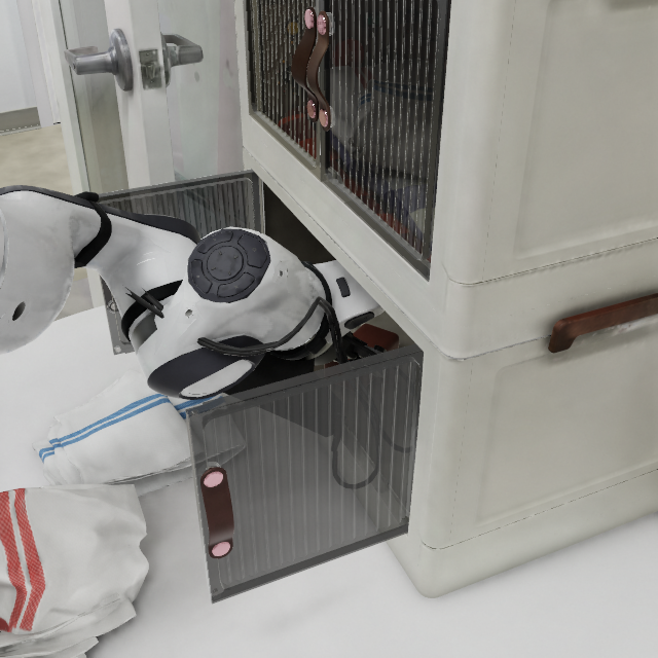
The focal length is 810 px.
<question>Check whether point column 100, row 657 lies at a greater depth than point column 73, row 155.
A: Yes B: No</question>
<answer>B</answer>
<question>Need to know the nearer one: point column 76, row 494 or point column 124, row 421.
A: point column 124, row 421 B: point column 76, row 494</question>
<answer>B</answer>
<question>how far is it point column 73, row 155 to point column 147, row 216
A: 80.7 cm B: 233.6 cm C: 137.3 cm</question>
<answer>C</answer>
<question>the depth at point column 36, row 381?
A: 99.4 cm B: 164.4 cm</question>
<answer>A</answer>
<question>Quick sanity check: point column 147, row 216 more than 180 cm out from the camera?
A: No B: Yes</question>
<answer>A</answer>
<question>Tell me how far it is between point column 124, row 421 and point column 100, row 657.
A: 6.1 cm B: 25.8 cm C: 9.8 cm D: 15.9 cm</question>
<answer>B</answer>
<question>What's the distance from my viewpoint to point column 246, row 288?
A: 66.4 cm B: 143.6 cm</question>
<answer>A</answer>
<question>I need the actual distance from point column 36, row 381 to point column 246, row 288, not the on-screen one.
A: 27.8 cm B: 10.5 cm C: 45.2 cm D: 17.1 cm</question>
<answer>C</answer>
